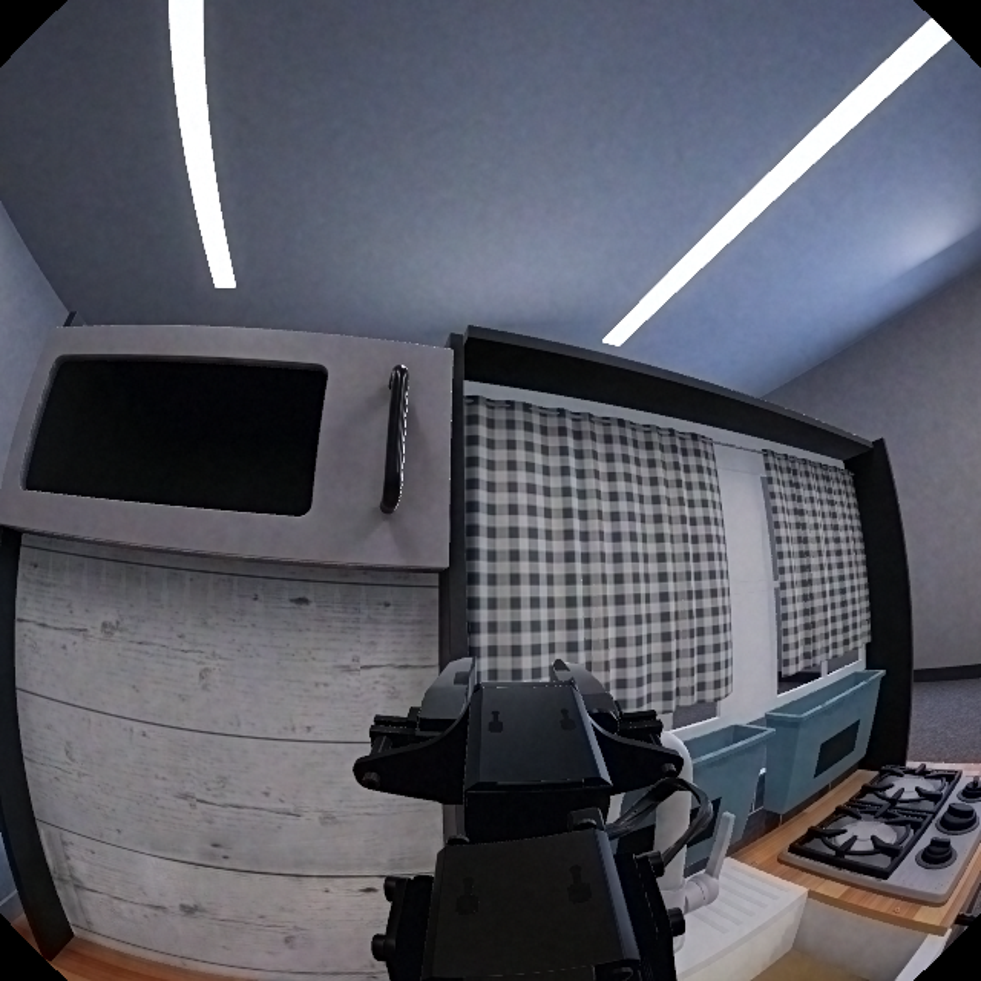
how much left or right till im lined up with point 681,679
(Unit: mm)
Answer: 164 millimeters to the right
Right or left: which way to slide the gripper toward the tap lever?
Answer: Right
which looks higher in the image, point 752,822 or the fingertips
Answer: The fingertips
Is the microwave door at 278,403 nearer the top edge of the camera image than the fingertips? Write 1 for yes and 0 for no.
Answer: 1
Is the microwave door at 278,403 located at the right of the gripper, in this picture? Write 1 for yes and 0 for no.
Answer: 0
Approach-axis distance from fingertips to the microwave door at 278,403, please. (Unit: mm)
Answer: 90 millimeters
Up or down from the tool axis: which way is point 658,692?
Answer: Down
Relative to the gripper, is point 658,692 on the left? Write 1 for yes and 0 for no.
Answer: 0
